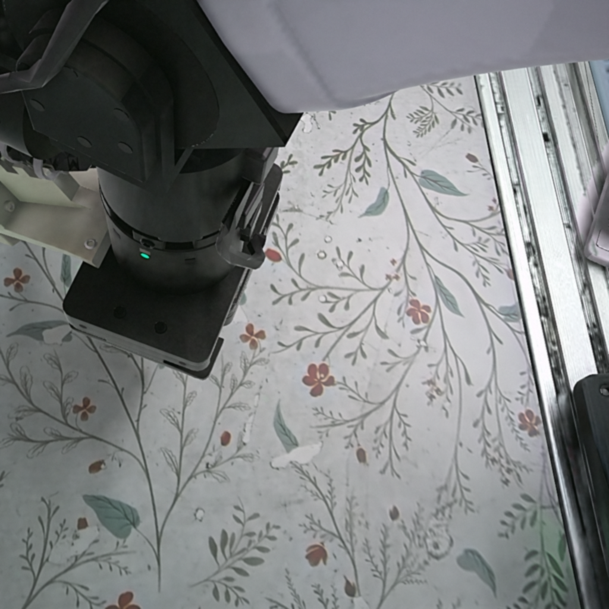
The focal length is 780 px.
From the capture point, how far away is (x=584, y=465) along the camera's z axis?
18.21 inches

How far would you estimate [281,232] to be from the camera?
48.6cm

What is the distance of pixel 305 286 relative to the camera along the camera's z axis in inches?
18.73

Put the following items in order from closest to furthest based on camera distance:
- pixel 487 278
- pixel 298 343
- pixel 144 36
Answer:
pixel 144 36 < pixel 298 343 < pixel 487 278

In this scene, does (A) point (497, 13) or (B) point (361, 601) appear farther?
(B) point (361, 601)

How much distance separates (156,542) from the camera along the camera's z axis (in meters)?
0.41

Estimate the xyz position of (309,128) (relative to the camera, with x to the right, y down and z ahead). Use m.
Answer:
(0.003, -0.117, 0.516)

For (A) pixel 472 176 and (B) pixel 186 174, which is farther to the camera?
(A) pixel 472 176

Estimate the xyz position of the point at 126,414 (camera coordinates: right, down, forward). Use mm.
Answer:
(-99, 62, 433)

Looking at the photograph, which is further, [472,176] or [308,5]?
[472,176]

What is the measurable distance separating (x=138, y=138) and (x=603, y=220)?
405 mm

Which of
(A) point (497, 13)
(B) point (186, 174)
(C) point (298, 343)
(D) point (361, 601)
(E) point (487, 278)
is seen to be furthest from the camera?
(E) point (487, 278)

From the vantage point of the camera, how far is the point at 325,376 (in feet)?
1.50

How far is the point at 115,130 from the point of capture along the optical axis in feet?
0.59

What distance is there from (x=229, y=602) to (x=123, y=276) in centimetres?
18.9

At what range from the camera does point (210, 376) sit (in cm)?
44.8

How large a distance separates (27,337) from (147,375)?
0.07 meters

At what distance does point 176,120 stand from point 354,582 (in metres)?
0.30

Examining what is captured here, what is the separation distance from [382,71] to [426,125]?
0.39 meters

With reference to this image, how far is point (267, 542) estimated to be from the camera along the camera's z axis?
42.0 centimetres

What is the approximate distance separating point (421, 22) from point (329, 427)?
32.7 cm

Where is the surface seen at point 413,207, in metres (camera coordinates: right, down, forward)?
(0.071, -0.063, 0.506)

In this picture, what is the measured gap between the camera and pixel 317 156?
50.9cm
